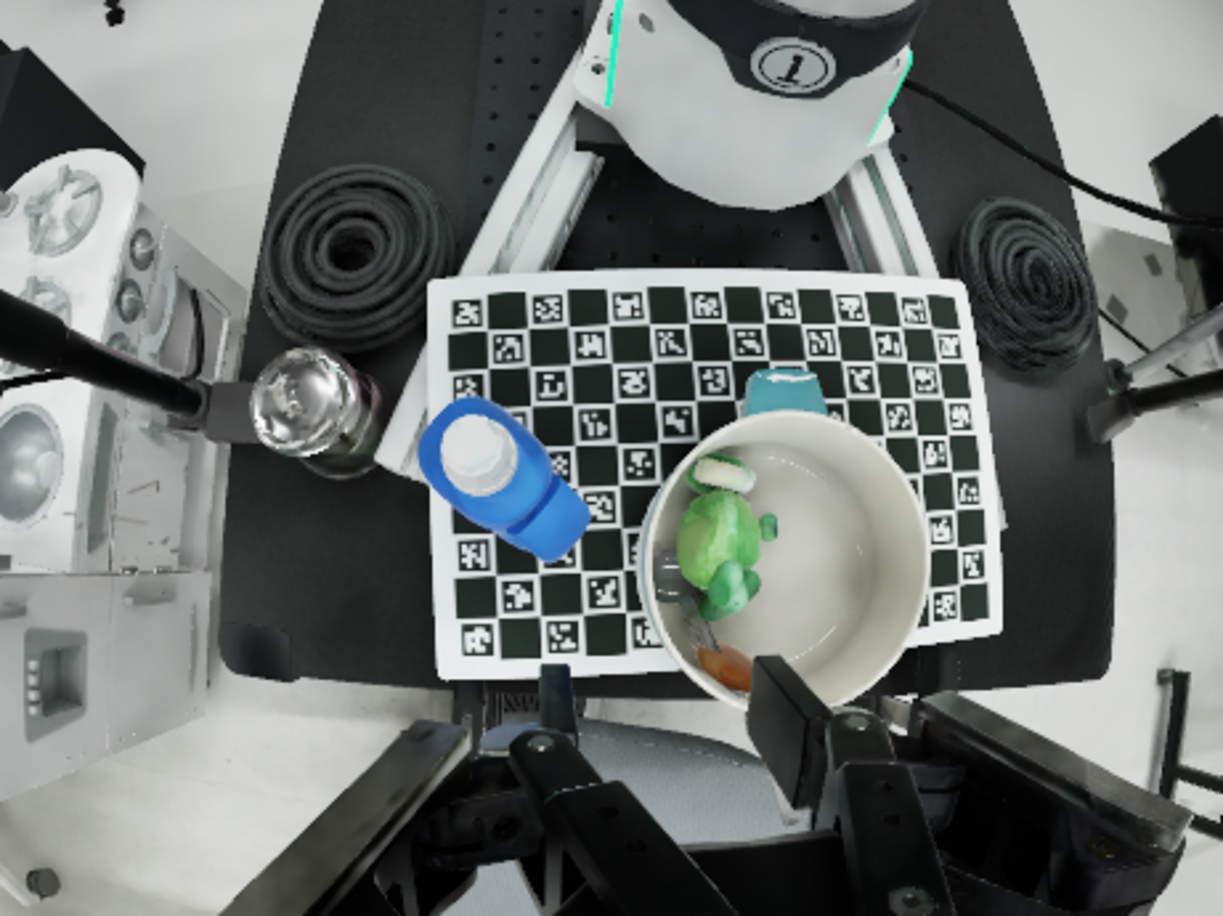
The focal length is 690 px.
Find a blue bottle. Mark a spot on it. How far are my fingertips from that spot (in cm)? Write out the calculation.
Where the fingertips would meet: at (659, 691), depth ≈ 16.7 cm
Blue bottle: at (545, 511), depth ≈ 23.7 cm
Forward = object depth - fingertip depth = 23.7 - 16.7 = 7.0 cm
Right of the fingertips ≈ -2.8 cm
Down from the fingertips ≈ -4.4 cm
Straight-line distance = sqrt(forward^2 + right^2 + down^2) = sqrt(7.0^2 + (-2.8)^2 + (-4.4)^2) = 8.7 cm
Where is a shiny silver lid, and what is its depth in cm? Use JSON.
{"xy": [287, 407], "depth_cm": 32.0}
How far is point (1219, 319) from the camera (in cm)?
27.5
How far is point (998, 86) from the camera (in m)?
0.412
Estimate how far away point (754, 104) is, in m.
0.262
